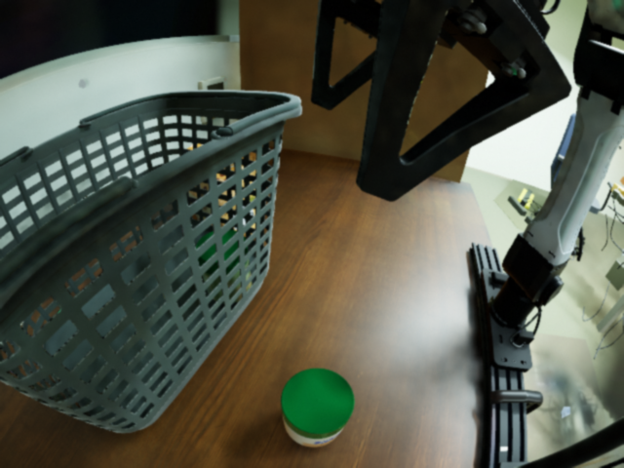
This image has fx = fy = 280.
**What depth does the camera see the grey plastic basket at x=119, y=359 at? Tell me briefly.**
Roughly 6.5 inches from the viewpoint.

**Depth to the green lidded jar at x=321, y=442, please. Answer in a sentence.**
It's about 8.8 inches away.

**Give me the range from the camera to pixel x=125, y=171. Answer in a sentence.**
The depth is 14.6 inches.

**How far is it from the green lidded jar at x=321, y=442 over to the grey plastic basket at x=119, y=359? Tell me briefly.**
Roughly 7.8 inches.

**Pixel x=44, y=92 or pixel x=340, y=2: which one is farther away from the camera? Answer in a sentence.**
Pixel x=44, y=92 is further.

